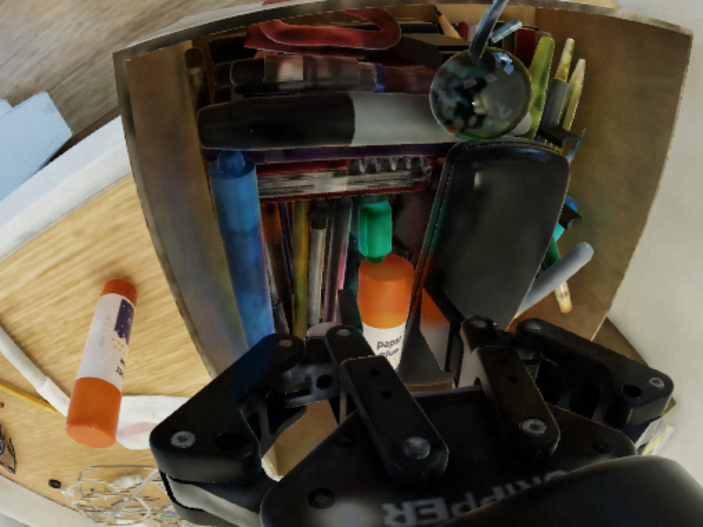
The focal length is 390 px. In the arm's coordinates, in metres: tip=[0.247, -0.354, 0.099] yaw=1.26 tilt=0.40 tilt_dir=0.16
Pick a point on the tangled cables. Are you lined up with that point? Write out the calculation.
Tangled cables: at (105, 512)
Spot straight below the gripper: (381, 296)
Error right in the image: about -0.287 m
Error up in the image: about -0.345 m
Image right, in the arm's axes = (cos(yaw), sin(yaw)) = (cos(1.26), sin(1.26)) = (0.306, 0.952)
Image up, in the arm's axes = (-sin(yaw), cos(yaw)) = (-0.952, 0.306)
Move = error right * image right + error up * image up = -0.287 * (0.306, 0.952) + (-0.345) * (-0.952, 0.306) = (0.241, -0.379) m
Target = tip + move = (0.247, -0.354) + (0.241, -0.379) = (0.488, -0.733) m
Length of the move = sqrt(0.241^2 + (-0.379)^2) = 0.449 m
Lined up (within 0.02 m)? 0.449 >= 0.02, so no
